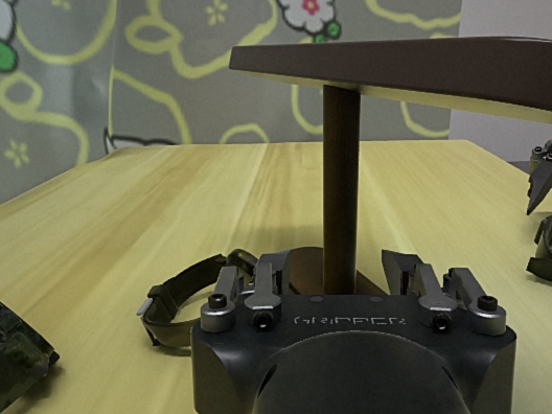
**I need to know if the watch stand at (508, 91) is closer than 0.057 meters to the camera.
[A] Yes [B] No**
[B] No

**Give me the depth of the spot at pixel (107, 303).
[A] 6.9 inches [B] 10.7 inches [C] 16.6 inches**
[B] 10.7 inches

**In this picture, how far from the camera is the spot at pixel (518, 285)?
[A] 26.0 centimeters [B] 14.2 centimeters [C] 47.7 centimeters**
[A] 26.0 centimeters

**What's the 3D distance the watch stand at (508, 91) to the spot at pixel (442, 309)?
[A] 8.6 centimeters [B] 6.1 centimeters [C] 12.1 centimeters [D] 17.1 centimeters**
[B] 6.1 centimeters

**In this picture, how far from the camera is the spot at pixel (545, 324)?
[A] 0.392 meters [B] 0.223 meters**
[B] 0.223 meters

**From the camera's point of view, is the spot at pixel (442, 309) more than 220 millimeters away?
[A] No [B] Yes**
[A] No

